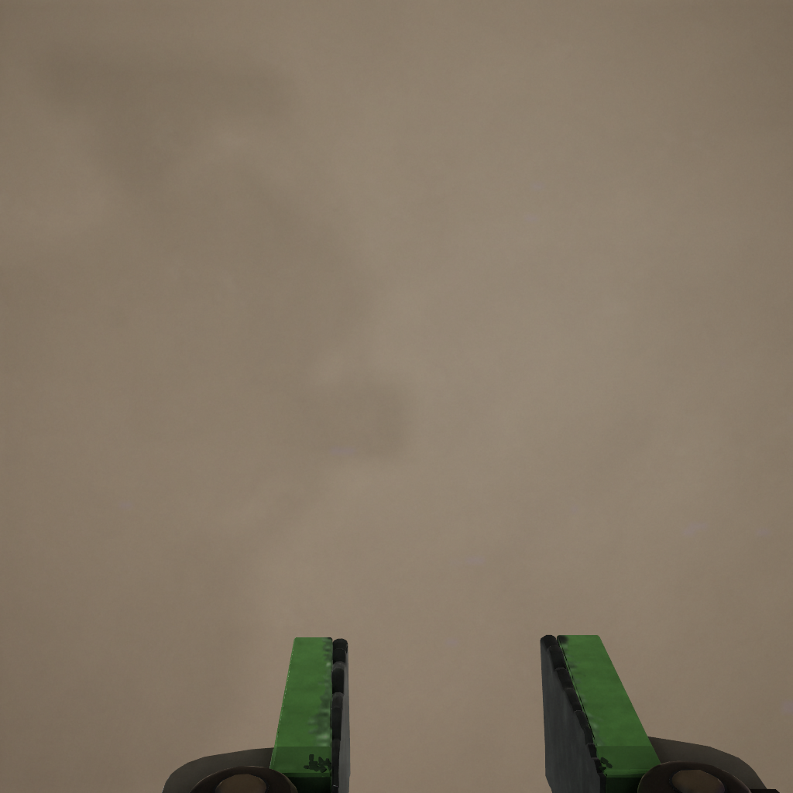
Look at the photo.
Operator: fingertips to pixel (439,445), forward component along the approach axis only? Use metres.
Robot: 0.195 m.
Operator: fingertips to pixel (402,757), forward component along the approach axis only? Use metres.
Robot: 0.196 m.
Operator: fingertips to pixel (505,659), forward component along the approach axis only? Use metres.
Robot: 0.196 m.
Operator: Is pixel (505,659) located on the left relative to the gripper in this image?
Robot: No.
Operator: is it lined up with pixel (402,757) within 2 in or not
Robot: No.
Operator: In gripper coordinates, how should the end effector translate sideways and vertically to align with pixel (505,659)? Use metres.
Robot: Right: 0.035 m, down: 0.083 m.
